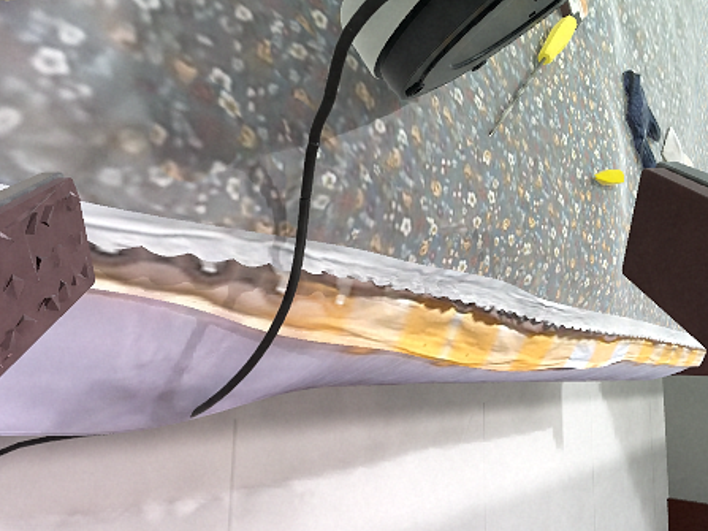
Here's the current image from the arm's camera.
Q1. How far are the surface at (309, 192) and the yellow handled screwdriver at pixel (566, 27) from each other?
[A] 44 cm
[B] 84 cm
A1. A

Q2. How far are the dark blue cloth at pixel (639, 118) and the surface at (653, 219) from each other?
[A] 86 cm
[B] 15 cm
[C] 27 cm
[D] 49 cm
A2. A

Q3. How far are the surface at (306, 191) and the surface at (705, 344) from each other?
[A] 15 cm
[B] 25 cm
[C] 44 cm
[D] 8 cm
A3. B

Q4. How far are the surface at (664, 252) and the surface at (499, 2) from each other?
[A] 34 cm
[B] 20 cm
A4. B

